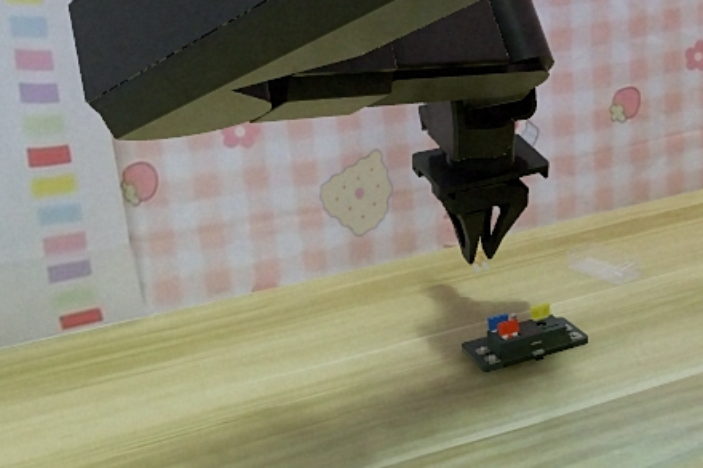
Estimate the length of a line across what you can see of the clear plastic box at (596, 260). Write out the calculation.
Real span ≈ 7.8 cm
Edge pixels: (567, 251), (640, 274)
Apparent span = √((640 - 567)² + (274 - 251)²) = 77 px
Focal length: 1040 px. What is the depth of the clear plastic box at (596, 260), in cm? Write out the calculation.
Distance from the camera = focal length × real span / apparent span = 1040 × 7.8 / 77 = 105.4 cm
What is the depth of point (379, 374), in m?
0.846
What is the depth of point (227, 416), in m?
0.798
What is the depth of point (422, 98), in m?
0.738
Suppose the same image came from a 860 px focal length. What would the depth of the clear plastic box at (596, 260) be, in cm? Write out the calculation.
Distance from the camera = focal length × real span / apparent span = 860 × 7.8 / 77 = 87.1 cm
